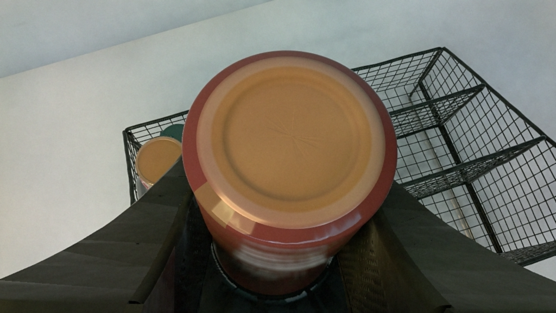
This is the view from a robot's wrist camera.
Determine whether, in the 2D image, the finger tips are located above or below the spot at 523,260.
In the 2D image, the finger tips are above the spot at 523,260.
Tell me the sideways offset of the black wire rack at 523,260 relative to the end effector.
17.1 cm right, roughly.
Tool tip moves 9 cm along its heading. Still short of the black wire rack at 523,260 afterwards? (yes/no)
yes
